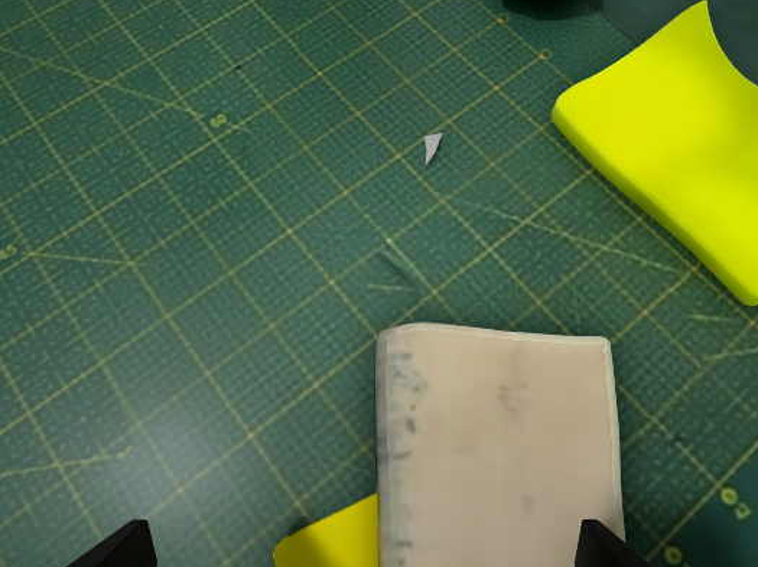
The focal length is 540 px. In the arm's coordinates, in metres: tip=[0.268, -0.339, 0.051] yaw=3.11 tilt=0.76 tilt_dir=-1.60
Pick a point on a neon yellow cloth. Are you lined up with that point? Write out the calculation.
Neon yellow cloth: pixel (713, 124)
Spot straight below the gripper: (373, 526)
Offset right in the picture ≈ 0.126 m
Offset up in the picture ≈ 0.138 m
Picture right, in the arm's axes = (cos(yaw), sin(yaw)) = (cos(3.11), sin(3.11)) = (-1.000, 0.032)
Picture up, in the arm's axes = (-sin(yaw), cos(yaw)) = (-0.032, -1.000)
Move = offset right × picture right + offset up × picture up = 0.126 × (-1.000, 0.032) + 0.138 × (-0.032, -1.000) = (-0.130, -0.134) m
Goal = tip + move = (0.268, -0.339) + (-0.130, -0.134) = (0.138, -0.473) m
Distance to move = √((-0.130)² + (-0.134)²) = 0.187 m
Lined up (within 0.02 m)? 0.187 ≥ 0.02, so no
